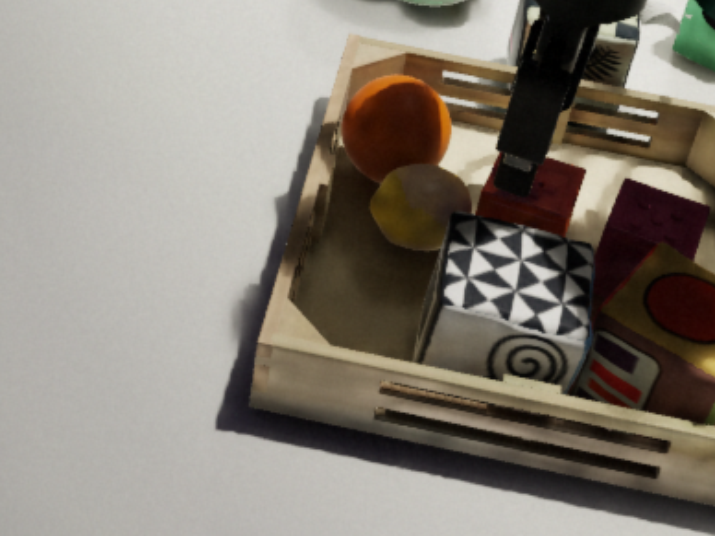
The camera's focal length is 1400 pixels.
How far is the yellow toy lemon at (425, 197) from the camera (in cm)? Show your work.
True span: about 5.5 cm
Edges: (388, 239), (449, 171)
Apparent span = sqrt((449 - 388)^2 + (239 - 171)^2) = 91 px
Distance = focal length * true span / apparent span = 1400 * 5.5 / 91 = 84.6 cm
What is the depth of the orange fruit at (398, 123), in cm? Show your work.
True span: about 6.9 cm
Edges: (342, 142), (447, 108)
Apparent span = sqrt((447 - 342)^2 + (142 - 108)^2) = 110 px
Distance = focal length * true span / apparent span = 1400 * 6.9 / 110 = 87.8 cm
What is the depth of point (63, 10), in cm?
102.2
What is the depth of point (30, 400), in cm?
74.0
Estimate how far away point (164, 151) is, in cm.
91.2
